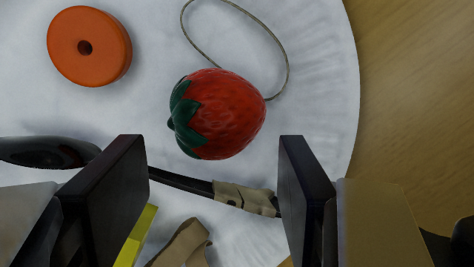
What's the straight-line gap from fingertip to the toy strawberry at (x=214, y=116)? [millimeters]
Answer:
29 millimeters
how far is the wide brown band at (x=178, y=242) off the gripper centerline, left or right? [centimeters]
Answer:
left by 2.4 centimeters
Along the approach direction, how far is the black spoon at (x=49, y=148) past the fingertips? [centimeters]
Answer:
4.3 centimeters
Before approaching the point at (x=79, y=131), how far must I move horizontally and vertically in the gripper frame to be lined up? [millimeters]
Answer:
left by 77 millimeters and down by 14 millimeters
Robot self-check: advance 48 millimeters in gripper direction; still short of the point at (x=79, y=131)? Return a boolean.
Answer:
true
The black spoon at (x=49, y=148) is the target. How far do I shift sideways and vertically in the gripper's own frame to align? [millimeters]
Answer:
left by 78 millimeters and down by 13 millimeters
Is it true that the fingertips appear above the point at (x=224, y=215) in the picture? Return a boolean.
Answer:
true
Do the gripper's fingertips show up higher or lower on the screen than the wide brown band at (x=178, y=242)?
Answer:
higher
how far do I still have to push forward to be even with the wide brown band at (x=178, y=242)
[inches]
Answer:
1.9 inches
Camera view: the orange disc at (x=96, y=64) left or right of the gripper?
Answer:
left
